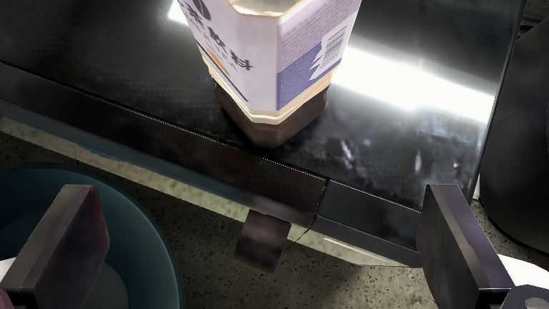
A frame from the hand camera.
Operator: Determine whether the surface at (508, 146) or the surface at (277, 129) is closer to the camera.
Options: the surface at (508, 146) | the surface at (277, 129)
Robot: the surface at (277, 129)
Operator: If I'm looking through this camera, how far away is the surface at (259, 267)?
Options: 1308 mm | 2647 mm | 647 mm | 320 mm
Robot: 320 mm
Operator: How far away from the viewer does the surface at (463, 55) sit?
Options: 583 mm | 317 mm
Robot: 317 mm
Operator: Now find how far the surface at (508, 146) is from the surface at (277, 129).
Options: 345 mm | 208 mm | 76 mm | 126 mm
Robot: 345 mm
Operator: Calculate the distance from the surface at (463, 55) to the surface at (13, 77).
Options: 138 mm | 63 mm | 303 mm | 29 mm
Robot: 303 mm
Operator: What's the as-the-crow-flies distance from the surface at (395, 260) to the surface at (196, 146)?
Options: 231 mm | 148 mm | 96 mm
Robot: 148 mm
Operator: Distance of the surface at (13, 77) from the lens?
Options: 311 mm | 596 mm
Robot: 311 mm
